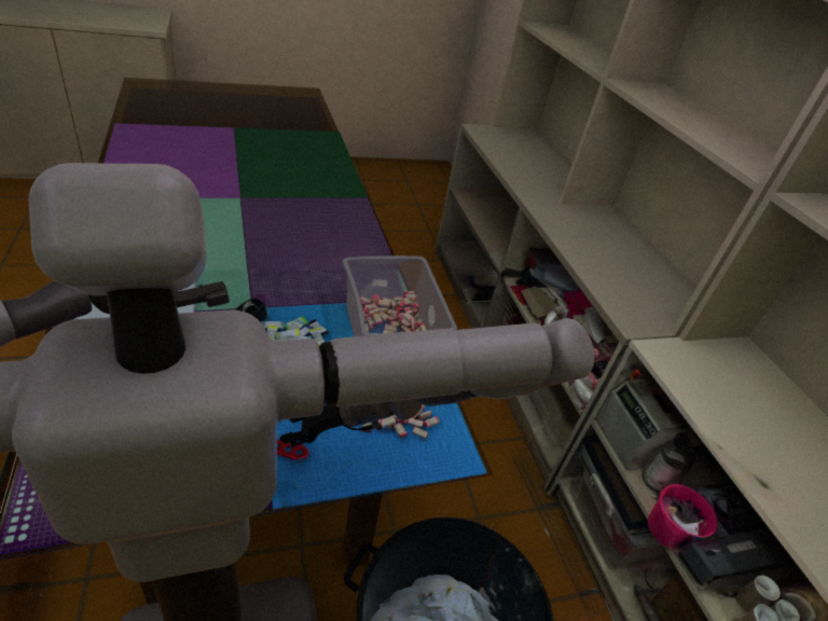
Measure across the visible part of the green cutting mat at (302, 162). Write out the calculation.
Actual size: about 44.6 cm
Endpoints: (237, 162), (352, 162)
Size in pixels = 352 - 237 = 115 px
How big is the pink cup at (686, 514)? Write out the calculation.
Actual size: about 17.2 cm
Endpoints: (669, 548), (698, 493)
Size in pixels = sqrt((698 - 669)^2 + (548 - 493)^2) = 62 px
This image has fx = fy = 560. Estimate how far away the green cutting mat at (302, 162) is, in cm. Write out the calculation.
Distance from the camera = focal length * actual size / size in pixels = 560 * 44.6 / 115 = 217.2 cm
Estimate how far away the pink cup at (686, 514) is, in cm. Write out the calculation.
Distance from the camera = focal length * actual size / size in pixels = 560 * 17.2 / 62 = 155.4 cm
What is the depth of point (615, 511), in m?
1.71
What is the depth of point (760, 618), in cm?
130.6
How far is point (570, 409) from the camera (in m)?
2.04
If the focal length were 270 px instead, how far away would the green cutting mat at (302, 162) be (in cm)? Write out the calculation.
Distance from the camera = focal length * actual size / size in pixels = 270 * 44.6 / 115 = 104.7 cm
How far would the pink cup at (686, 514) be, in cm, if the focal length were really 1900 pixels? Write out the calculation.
Distance from the camera = focal length * actual size / size in pixels = 1900 * 17.2 / 62 = 527.1 cm
